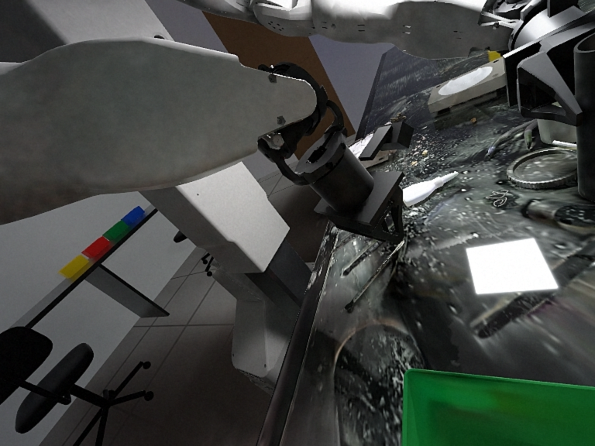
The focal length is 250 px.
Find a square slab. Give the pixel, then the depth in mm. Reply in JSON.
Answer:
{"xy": [473, 79], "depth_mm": 532}

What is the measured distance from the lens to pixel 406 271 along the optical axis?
0.322 metres

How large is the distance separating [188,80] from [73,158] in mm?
84

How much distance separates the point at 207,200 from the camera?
1.823ft

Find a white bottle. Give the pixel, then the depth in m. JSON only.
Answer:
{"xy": [411, 193], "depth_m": 0.405}

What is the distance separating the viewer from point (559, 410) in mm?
130

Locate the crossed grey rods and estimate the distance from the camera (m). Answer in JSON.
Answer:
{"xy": [528, 141], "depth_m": 0.358}

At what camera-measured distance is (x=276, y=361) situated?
841 mm

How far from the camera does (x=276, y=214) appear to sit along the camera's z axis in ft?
2.316

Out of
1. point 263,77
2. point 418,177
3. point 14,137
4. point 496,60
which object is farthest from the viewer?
point 496,60

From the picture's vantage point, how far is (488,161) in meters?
0.387

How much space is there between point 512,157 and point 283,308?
684 millimetres

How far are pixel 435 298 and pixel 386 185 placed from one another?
0.134 m

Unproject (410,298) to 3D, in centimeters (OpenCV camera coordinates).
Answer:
(13.0, 8.7, 29.1)

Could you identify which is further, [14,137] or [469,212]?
[469,212]

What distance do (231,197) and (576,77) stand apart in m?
0.556

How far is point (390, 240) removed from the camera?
31.9 centimetres

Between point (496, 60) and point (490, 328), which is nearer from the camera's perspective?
point (490, 328)

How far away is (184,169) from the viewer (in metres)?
0.171

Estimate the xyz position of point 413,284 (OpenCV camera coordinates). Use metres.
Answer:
(0.138, 0.073, 0.303)
